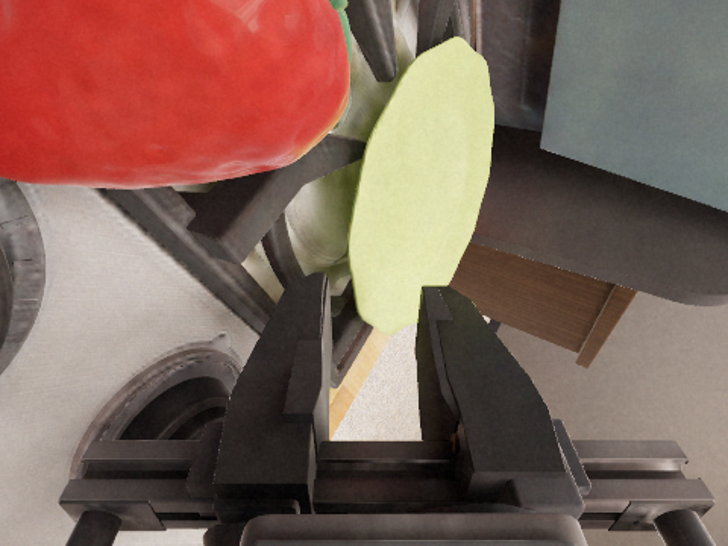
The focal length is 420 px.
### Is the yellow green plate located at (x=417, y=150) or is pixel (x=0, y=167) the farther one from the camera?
the yellow green plate located at (x=417, y=150)

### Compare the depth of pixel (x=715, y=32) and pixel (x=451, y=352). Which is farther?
pixel (x=715, y=32)

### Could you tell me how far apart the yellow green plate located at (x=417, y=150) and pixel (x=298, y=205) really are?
4.0 cm

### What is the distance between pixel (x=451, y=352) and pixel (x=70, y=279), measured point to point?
7.1 cm

